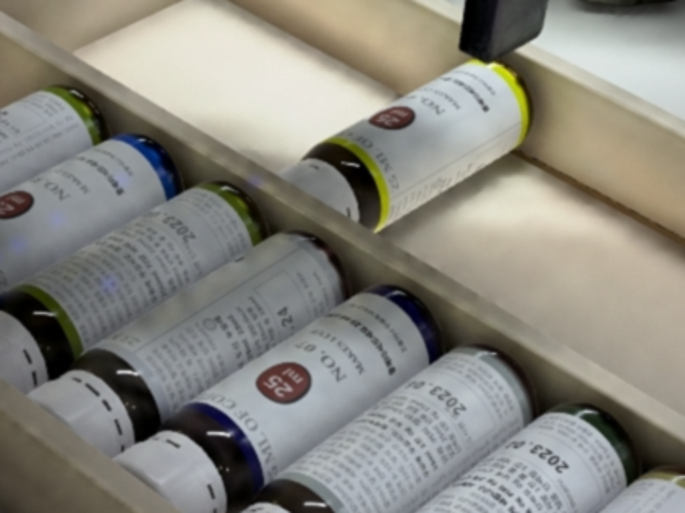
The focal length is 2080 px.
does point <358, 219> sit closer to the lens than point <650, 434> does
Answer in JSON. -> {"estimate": false}
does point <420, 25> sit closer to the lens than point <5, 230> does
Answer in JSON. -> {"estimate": false}
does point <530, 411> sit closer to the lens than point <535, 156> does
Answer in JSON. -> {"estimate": true}
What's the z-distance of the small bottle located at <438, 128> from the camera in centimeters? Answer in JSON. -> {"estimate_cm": 47.3}
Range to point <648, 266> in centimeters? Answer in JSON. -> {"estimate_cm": 47.8}
